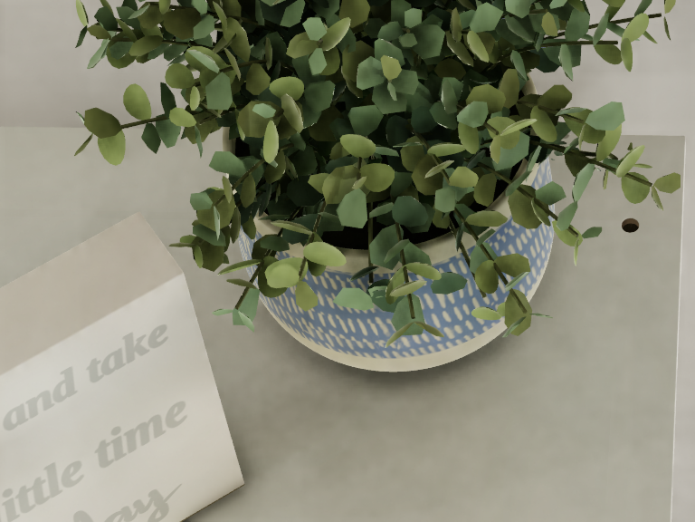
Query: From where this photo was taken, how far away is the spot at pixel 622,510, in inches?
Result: Judging by eye, the spot at pixel 622,510 is 47.3 inches from the camera.
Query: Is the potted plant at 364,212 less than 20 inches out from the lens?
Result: no
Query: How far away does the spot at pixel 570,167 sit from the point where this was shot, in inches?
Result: The scene depth at the spot at pixel 570,167 is 44.6 inches.
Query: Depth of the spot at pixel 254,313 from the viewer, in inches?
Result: From the viewpoint of this photo, the spot at pixel 254,313 is 44.0 inches away.
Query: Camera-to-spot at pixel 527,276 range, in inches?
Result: The spot at pixel 527,276 appears at a camera distance of 48.0 inches.
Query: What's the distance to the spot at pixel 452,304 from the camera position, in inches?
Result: The distance from the camera to the spot at pixel 452,304 is 46.9 inches.
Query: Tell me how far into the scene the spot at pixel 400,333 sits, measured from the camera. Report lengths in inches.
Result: Looking through the camera, the spot at pixel 400,333 is about 42.7 inches away.
